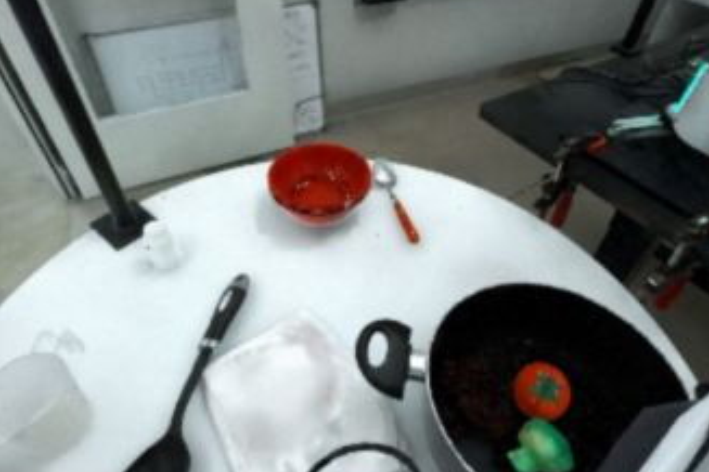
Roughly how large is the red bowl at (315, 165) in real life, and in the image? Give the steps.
Real size ≈ 16.4 cm
Edge pixels: (266, 176), (370, 176)
Apparent size = 370 − 266 = 104 px
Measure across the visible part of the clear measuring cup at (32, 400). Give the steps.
Real size ≈ 10.8 cm
Edge pixels: (32, 344), (32, 454)
Apparent size = 454 − 344 = 110 px
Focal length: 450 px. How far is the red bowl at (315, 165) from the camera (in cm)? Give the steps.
Depth = focal length × real size ÷ apparent size = 450 × 16.4 ÷ 104 = 71.0 cm
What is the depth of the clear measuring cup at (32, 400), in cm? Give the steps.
Depth = focal length × real size ÷ apparent size = 450 × 10.8 ÷ 110 = 44.2 cm
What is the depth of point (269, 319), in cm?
60.5
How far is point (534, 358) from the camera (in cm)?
55.4
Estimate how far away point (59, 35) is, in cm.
145.3
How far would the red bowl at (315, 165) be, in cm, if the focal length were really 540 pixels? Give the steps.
Depth = focal length × real size ÷ apparent size = 540 × 16.4 ÷ 104 = 85.2 cm
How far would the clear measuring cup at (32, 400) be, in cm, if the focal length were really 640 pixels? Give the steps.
Depth = focal length × real size ÷ apparent size = 640 × 10.8 ÷ 110 = 62.8 cm
